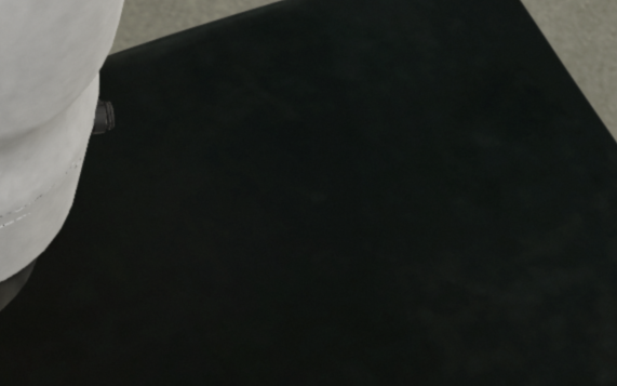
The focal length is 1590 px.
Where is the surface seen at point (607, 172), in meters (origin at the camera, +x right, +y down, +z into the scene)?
(0.191, -0.013, 1.022)

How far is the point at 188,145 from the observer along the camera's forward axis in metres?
0.950

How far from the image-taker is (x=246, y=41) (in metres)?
0.997

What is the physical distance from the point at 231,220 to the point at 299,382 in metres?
0.107

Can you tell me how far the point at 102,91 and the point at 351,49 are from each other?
166 millimetres

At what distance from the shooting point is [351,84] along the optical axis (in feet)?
3.289

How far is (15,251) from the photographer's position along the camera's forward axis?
0.430 m

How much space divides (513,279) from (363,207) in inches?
3.98

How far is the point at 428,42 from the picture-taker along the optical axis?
1034 mm

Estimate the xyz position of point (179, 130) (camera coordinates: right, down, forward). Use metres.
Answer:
(-0.077, -0.038, 0.954)

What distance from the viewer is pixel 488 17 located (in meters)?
1.057

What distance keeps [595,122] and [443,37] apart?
11.3 centimetres

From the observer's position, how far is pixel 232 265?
3.015 feet

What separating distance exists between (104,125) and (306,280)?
1.562 ft

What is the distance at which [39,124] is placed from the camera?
0.370 m

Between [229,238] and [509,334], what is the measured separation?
0.176 metres

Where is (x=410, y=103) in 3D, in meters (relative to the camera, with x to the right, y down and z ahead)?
(0.064, -0.056, 1.007)

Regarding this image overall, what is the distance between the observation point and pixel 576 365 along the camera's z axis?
37.29 inches
